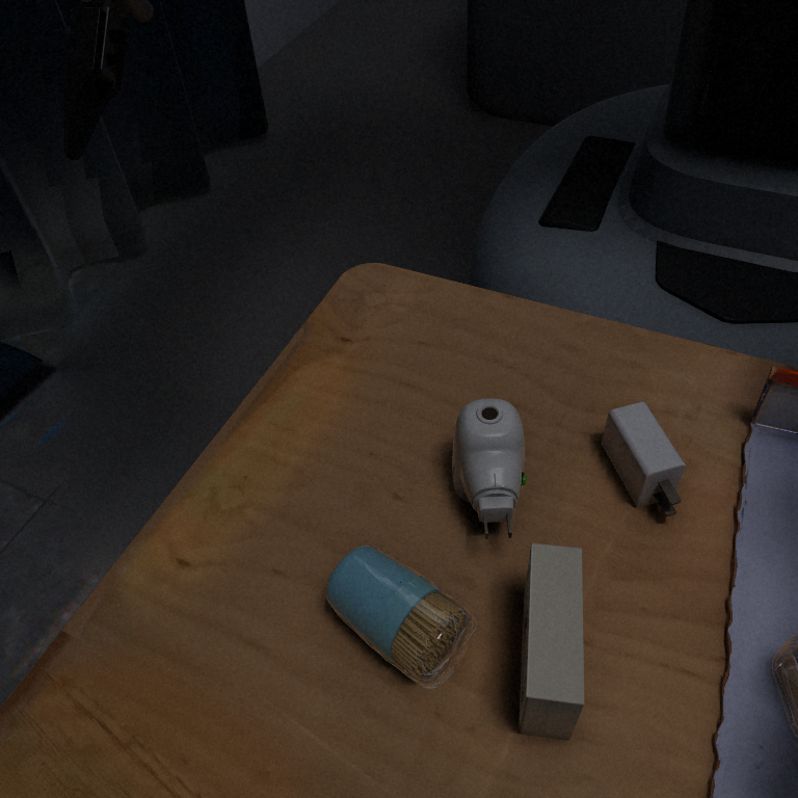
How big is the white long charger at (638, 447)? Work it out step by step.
Real span ≈ 6.5 cm
Opposite edges: (616, 408), (676, 512)
Span in the image = √((676 − 616)² + (512 − 408)²) = 120 px
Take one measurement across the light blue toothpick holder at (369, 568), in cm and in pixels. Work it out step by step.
Real span ≈ 3.9 cm
Opposite edges: (344, 622), (390, 556)
Span in the image = √((390 − 344)² + (622 − 556)²) = 80 px
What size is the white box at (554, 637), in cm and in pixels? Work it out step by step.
Real span ≈ 8.6 cm
Opposite edges: (550, 738), (558, 545)
Span in the image = √((558 − 550)² + (738 − 545)²) = 193 px
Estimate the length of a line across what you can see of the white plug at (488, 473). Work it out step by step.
Real span ≈ 6.7 cm
Opposite edges: (485, 399), (491, 522)
Span in the image = √((491 − 485)² + (522 − 399)²) = 123 px
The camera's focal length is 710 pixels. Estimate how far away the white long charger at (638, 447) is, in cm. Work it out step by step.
Distance = focal length × real span ÷ span in the image = 710 × 6.5 ÷ 120 = 38.5 cm
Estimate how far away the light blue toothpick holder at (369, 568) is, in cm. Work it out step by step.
Distance = focal length × real span ÷ span in the image = 710 × 3.9 ÷ 80 = 34.6 cm
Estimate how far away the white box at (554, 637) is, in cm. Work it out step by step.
Distance = focal length × real span ÷ span in the image = 710 × 8.6 ÷ 193 = 31.6 cm
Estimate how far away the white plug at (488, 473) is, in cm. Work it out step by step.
Distance = focal length × real span ÷ span in the image = 710 × 6.7 ÷ 123 = 38.7 cm
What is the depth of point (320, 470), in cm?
43.5
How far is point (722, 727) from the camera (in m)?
0.323
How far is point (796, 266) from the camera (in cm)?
63.8
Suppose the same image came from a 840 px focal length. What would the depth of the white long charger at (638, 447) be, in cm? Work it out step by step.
Distance = focal length × real span ÷ span in the image = 840 × 6.5 ÷ 120 = 45.5 cm
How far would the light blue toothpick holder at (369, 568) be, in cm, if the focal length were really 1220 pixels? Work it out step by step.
Distance = focal length × real span ÷ span in the image = 1220 × 3.9 ÷ 80 = 59.5 cm
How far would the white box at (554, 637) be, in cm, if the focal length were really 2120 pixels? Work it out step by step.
Distance = focal length × real span ÷ span in the image = 2120 × 8.6 ÷ 193 = 94.5 cm
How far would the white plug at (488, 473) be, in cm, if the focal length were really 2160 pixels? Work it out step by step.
Distance = focal length × real span ÷ span in the image = 2160 × 6.7 ÷ 123 = 117.7 cm
